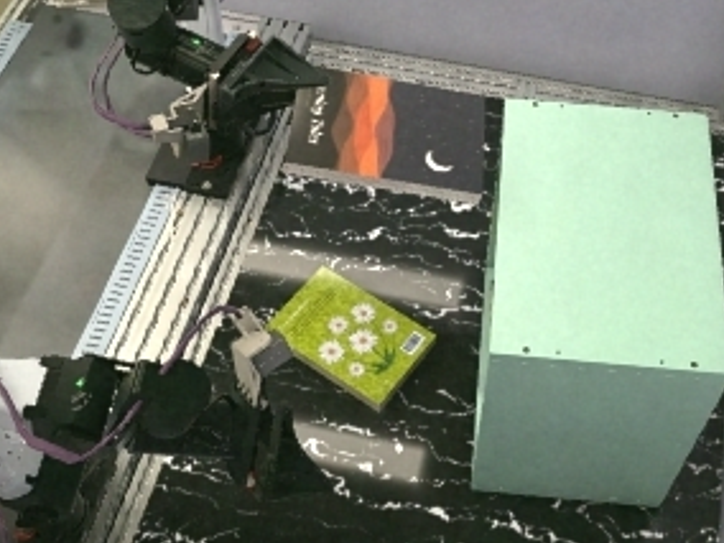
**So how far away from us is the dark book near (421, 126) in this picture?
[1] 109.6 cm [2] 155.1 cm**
1

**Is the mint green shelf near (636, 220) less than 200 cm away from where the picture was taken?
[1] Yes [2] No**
1

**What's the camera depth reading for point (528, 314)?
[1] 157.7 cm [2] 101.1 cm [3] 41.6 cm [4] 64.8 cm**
2

